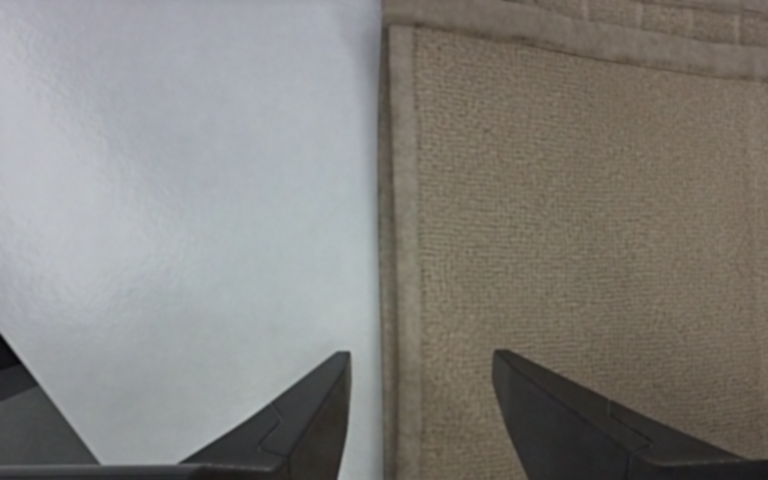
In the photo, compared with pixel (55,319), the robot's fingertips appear lower.
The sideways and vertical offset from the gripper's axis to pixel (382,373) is 1.1 cm left and 2.1 cm down.
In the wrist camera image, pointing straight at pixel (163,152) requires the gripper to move up.
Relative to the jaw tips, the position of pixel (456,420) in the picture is lower.
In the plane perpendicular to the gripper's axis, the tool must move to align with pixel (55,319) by 12.3 cm left and 0.6 cm up.
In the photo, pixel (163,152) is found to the left of the gripper.
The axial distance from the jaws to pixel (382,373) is 3.2 cm.
